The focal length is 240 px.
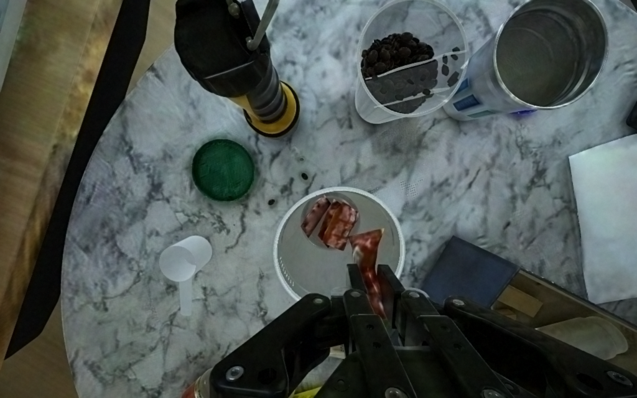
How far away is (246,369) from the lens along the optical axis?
2.92 inches

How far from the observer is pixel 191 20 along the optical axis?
134 mm

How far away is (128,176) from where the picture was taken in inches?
13.31

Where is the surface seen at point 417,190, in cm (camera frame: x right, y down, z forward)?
(13.9, -1.2, 34.4)

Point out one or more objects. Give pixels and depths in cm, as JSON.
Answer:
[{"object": "white plastic scoop", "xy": [193, 254], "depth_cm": 30.1}, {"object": "clear plastic cup", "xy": [424, 80], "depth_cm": 21.0}, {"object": "sweet", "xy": [321, 209], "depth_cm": 33.3}, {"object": "green lid", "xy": [234, 175], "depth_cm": 33.6}, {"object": "reddish-brown wrapper", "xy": [341, 221], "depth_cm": 32.3}]

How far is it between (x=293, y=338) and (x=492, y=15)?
1.443 ft

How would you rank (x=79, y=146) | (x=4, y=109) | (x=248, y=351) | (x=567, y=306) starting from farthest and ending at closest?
(x=567, y=306) > (x=79, y=146) > (x=4, y=109) > (x=248, y=351)

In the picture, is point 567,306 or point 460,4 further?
point 567,306

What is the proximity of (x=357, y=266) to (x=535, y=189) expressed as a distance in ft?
1.133

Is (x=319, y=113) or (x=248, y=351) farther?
(x=319, y=113)

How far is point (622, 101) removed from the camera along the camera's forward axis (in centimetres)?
33.3

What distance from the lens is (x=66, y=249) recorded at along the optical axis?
349 millimetres

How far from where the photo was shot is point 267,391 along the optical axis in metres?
0.067

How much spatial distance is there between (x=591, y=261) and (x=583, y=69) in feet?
0.963

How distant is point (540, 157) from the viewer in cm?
34.1

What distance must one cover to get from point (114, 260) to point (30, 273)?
9.6 centimetres

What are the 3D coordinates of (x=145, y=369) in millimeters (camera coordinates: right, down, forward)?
(-264, 261, 372)

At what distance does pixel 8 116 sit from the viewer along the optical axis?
280mm
